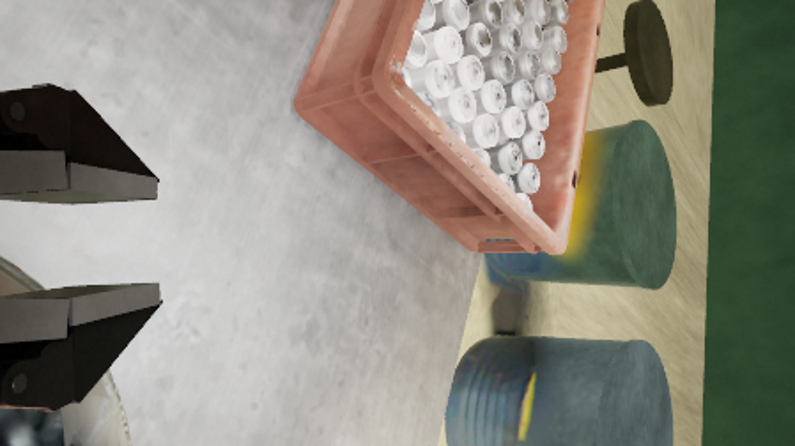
- Is the faded red crate located at column 362, row 121 at a distance of less than 700mm from the tips of the gripper fingers? (Y/N)
- Y
- In the gripper's own coordinates, how far up or down is the spot at column 505, row 188 from its approach axis in mm?
- 42mm up
- How far off is the spot at column 471, row 76 from the hand's fingertips in mm?
- Approximately 436mm
- Is the spot at column 505, row 188 located on the left relative to the gripper in this image? (Y/N)
- N
- What is the remaining forward travel for the fingers to reach the spot at column 505, row 188 in mm?
- Approximately 369mm
